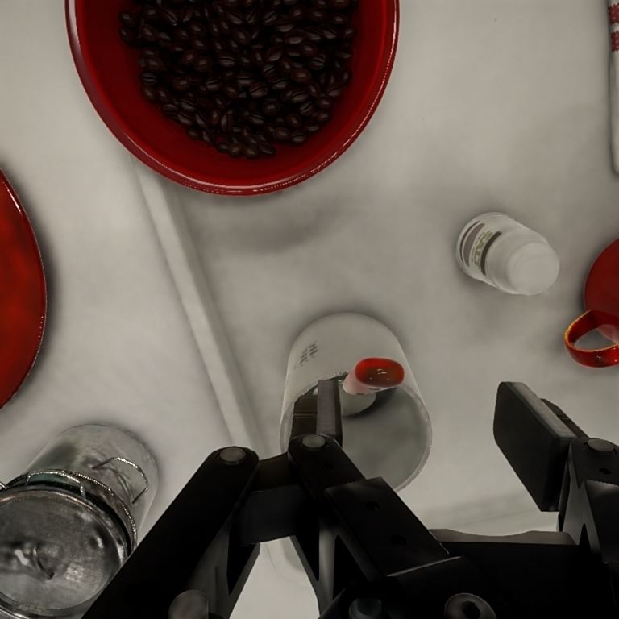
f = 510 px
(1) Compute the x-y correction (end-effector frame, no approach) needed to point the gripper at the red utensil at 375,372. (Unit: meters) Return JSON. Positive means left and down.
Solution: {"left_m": 0.01, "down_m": -0.01}
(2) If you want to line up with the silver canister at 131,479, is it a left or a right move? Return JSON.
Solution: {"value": "left"}
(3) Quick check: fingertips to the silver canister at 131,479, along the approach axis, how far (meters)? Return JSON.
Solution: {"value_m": 0.15}
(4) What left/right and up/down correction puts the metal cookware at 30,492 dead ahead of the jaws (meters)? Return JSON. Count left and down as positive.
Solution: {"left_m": 0.20, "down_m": 0.11}
